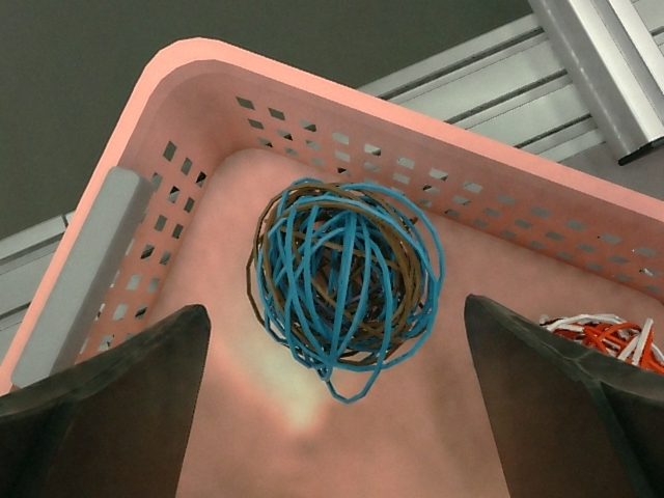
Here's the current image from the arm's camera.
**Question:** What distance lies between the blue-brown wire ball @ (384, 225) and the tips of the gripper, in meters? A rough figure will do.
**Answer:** 0.06

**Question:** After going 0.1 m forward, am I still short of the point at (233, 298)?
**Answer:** no

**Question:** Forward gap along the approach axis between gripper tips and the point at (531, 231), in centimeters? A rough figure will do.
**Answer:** 7

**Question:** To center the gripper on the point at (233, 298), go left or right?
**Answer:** left

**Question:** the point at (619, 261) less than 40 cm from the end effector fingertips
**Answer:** yes

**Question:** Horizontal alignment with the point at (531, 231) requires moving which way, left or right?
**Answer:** right

